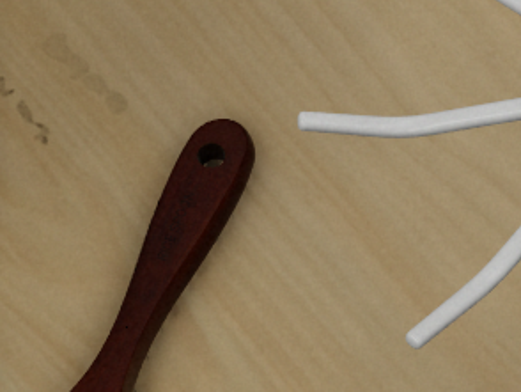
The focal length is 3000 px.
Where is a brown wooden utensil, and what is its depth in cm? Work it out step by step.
Location: (162, 281)
Endpoints: (140, 250), (193, 276)
Apparent size = sqrt((193 - 140)**2 + (276 - 250)**2) = 59 px
Physical size ~ 1.9 cm
Depth = focal length * physical size / apparent size = 3000 * 1.9 / 59 = 96.6 cm
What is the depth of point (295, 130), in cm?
99.6
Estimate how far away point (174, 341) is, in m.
0.962
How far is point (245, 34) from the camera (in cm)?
101.4
